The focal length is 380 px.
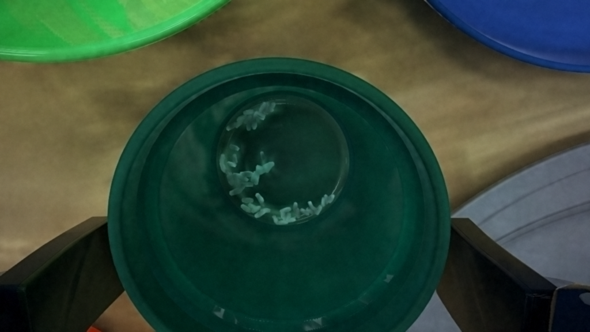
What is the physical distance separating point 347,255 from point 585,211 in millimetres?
117

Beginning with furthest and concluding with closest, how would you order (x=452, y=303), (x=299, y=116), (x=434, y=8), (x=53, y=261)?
(x=299, y=116), (x=434, y=8), (x=452, y=303), (x=53, y=261)

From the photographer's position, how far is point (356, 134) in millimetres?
135

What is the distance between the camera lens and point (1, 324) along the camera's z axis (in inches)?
2.38

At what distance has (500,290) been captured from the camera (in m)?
0.07

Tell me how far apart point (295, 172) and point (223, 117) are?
1.49 inches

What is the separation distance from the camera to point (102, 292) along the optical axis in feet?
0.30

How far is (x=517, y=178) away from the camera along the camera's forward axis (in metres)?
0.15

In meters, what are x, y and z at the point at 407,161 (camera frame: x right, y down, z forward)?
(0.028, -0.001, 0.094)

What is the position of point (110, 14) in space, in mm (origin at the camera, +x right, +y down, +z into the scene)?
(-51, -42, 107)

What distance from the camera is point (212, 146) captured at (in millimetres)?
156

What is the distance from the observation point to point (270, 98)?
155 mm

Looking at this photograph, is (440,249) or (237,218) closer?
(440,249)

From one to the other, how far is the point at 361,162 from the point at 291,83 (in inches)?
2.48

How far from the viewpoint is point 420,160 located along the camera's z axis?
8.2 cm

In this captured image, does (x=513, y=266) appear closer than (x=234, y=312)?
Yes

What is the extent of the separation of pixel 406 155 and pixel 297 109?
72 mm
